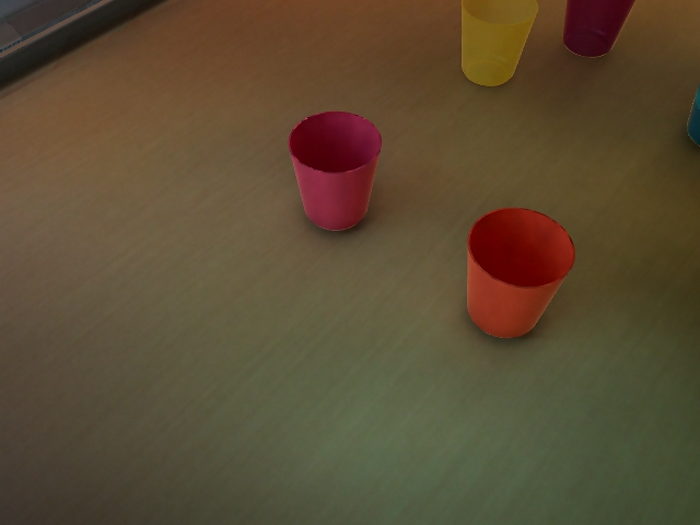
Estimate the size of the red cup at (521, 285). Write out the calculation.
Real size ≈ 9.9 cm
Opposite edges: (521, 207), (521, 335)
Apparent size = 335 - 207 = 128 px
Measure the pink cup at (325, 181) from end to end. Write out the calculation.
Real size ≈ 10.0 cm
Opposite edges: (316, 225), (341, 111)
Apparent size = sqrt((341 - 316)^2 + (225 - 111)^2) = 117 px
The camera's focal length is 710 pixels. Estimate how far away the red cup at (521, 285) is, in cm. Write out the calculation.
Depth = focal length * real size / apparent size = 710 * 9.9 / 128 = 54.9 cm
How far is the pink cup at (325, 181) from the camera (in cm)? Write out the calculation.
Depth = focal length * real size / apparent size = 710 * 10.0 / 117 = 60.7 cm
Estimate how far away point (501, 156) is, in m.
0.70
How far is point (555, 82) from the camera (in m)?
0.77
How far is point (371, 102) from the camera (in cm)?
75.0
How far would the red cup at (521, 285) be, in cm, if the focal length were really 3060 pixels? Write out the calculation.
Depth = focal length * real size / apparent size = 3060 * 9.9 / 128 = 236.7 cm
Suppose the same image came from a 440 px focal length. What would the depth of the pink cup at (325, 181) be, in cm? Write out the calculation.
Depth = focal length * real size / apparent size = 440 * 10.0 / 117 = 37.6 cm
